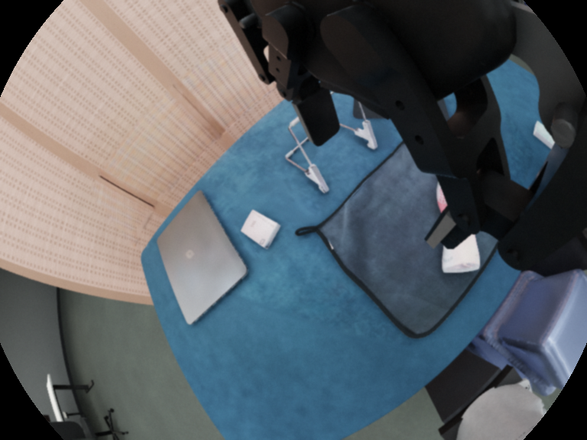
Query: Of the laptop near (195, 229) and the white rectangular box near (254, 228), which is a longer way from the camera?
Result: the laptop
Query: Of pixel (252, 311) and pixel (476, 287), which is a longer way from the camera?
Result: pixel (252, 311)
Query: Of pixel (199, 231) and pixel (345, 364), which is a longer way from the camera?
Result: pixel (199, 231)
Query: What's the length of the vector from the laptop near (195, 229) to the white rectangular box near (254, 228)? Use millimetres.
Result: roughly 187mm
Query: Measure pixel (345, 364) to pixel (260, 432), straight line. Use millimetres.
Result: roughly 254mm
